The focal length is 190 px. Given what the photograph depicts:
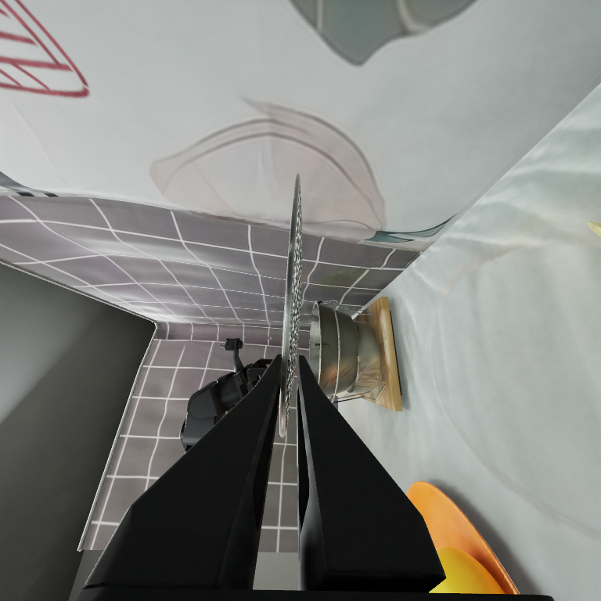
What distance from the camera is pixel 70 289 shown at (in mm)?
542

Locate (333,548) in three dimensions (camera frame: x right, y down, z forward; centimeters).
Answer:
(0.5, 3.9, 2.9)

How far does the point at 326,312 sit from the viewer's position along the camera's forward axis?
0.39 metres

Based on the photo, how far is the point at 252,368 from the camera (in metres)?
0.35

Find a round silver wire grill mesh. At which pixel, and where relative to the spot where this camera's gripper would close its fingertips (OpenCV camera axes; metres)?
(295, 219), offset (0.003, -0.082, -0.003)

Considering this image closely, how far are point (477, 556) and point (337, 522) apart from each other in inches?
12.71

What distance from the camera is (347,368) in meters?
0.35

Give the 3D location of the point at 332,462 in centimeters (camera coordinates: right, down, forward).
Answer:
(0.8, 3.8, 4.3)

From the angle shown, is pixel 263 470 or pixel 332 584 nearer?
pixel 332 584

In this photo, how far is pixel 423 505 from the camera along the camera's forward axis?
259 mm

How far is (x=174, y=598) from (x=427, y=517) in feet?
1.29

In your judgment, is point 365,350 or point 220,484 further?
point 365,350

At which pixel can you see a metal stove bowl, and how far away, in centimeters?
(343, 369), 35.0 centimeters

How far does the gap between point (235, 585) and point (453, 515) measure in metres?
0.32

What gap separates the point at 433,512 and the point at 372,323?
0.28m

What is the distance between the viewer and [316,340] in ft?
1.79

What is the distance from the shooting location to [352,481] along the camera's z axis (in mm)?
39

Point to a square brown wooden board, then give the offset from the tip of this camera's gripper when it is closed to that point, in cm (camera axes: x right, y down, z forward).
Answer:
(392, 394), offset (16.5, 12.6, 21.3)

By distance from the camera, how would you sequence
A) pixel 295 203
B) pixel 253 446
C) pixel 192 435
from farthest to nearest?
1. pixel 192 435
2. pixel 295 203
3. pixel 253 446

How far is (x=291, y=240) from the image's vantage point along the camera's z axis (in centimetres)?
9.9
